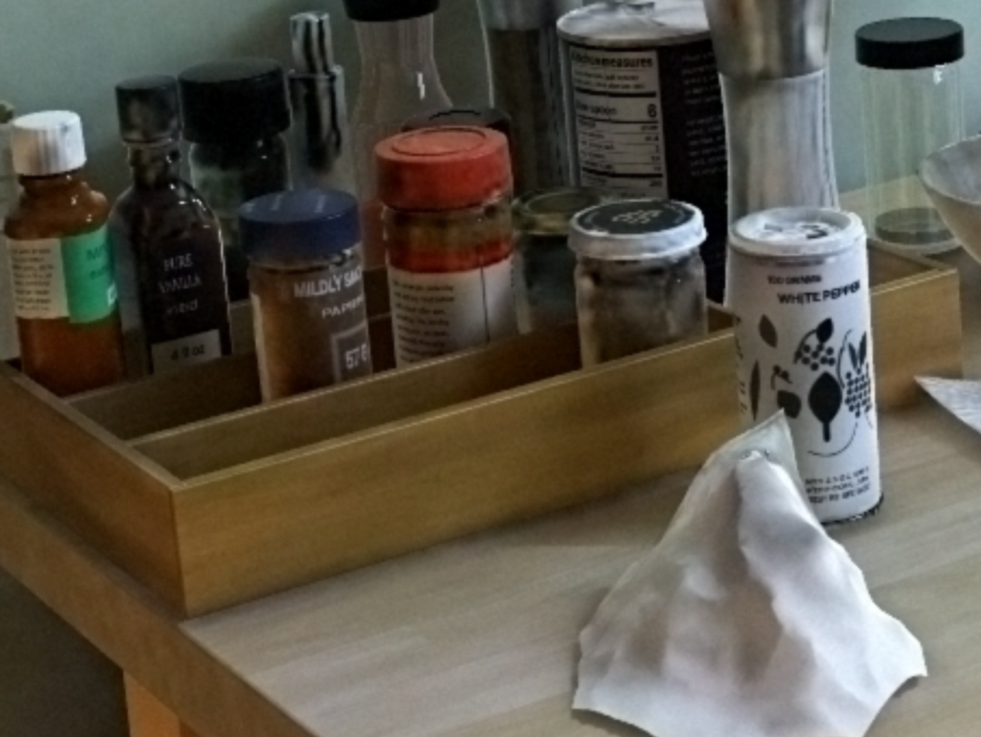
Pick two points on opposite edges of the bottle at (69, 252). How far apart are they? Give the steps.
Actual size ~ 4.2 cm
Endpoints: (9, 259), (112, 248)
Size in pixels = sqrt((112 - 9)**2 + (259 - 248)**2) = 104 px
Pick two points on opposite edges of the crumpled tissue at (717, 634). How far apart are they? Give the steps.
Actual size ~ 9.8 cm
Endpoints: (590, 708), (848, 558)
Size in pixels = sqrt((848 - 590)**2 + (708 - 558)**2) = 298 px
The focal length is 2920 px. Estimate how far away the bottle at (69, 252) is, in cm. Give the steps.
Distance from the camera = focal length * actual size / size in pixels = 2920 * 4.2 / 104 = 117.9 cm
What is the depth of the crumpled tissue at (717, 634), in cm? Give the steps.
Distance from the camera = focal length * actual size / size in pixels = 2920 * 9.8 / 298 = 96.0 cm
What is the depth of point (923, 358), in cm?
120.3
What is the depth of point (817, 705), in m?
0.927
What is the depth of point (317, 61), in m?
1.279
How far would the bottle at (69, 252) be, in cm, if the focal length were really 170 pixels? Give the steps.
Distance from the camera = focal length * actual size / size in pixels = 170 * 4.2 / 104 = 6.9 cm
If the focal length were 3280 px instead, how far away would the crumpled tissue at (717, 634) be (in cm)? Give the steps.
Distance from the camera = focal length * actual size / size in pixels = 3280 * 9.8 / 298 = 107.9 cm
